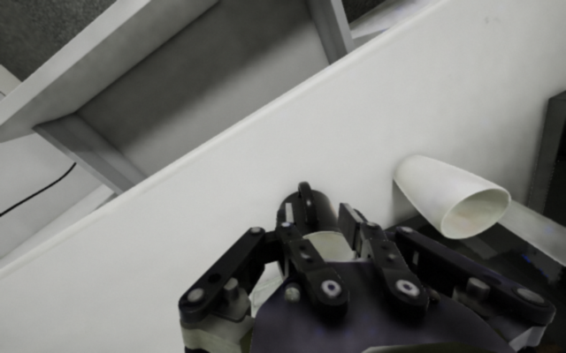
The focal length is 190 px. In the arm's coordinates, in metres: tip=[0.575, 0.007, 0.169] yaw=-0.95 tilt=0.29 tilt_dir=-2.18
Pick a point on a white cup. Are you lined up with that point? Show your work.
White cup: pixel (455, 196)
Going straight down, the gripper lands at: (295, 160)
Offset right in the picture: about 0.147 m
Offset up in the picture: about -0.002 m
Picture right, in the arm's axes = (cos(yaw), sin(yaw)) = (cos(-0.95), sin(-0.95)) = (0.582, -0.813)
Picture up, in the arm's axes = (-sin(yaw), cos(yaw)) = (0.813, 0.582)
Move = offset right * picture right + offset up * picture up = 0.147 * (0.582, -0.813) + (-0.002) * (0.813, 0.582) = (0.084, -0.121) m
Target = tip + move = (0.575, 0.007) + (0.084, -0.121) = (0.659, -0.114) m
Length of the move = sqrt(0.084^2 + (-0.121)^2) = 0.147 m
Lined up (within 0.02 m)? 0.147 >= 0.02, so no
